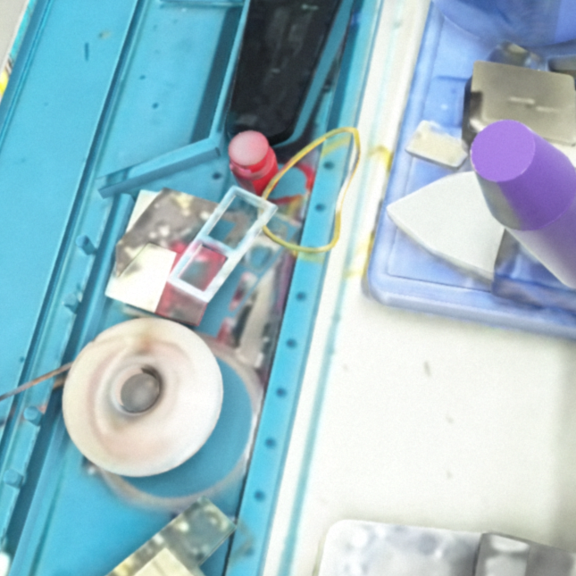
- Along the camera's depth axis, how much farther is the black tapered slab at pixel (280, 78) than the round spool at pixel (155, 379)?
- 1.9 inches.
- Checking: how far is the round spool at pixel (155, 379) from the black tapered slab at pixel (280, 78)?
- 4.5 inches.
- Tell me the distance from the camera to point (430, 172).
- 12.2 inches.
